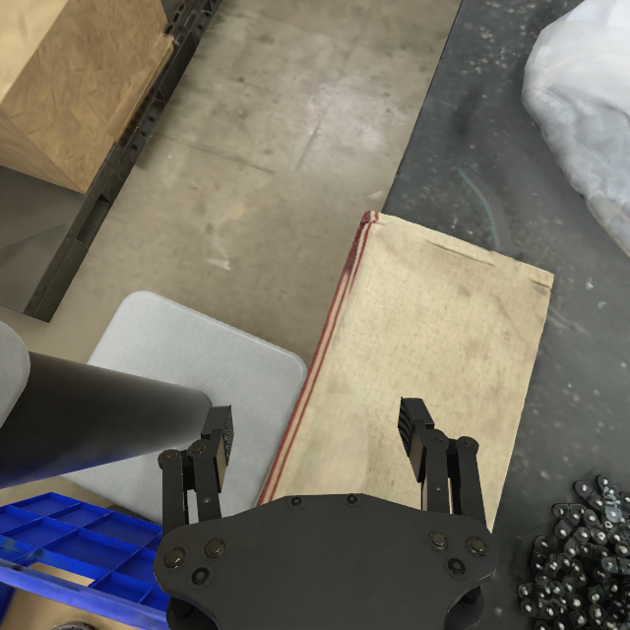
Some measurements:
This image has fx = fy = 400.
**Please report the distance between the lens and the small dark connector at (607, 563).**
0.261 m.

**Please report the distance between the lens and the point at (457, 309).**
0.313 m.

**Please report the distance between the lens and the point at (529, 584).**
0.268 m.

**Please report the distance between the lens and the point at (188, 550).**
0.105 m.

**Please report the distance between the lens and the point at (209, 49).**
1.526 m.

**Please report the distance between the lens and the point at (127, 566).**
0.667 m.

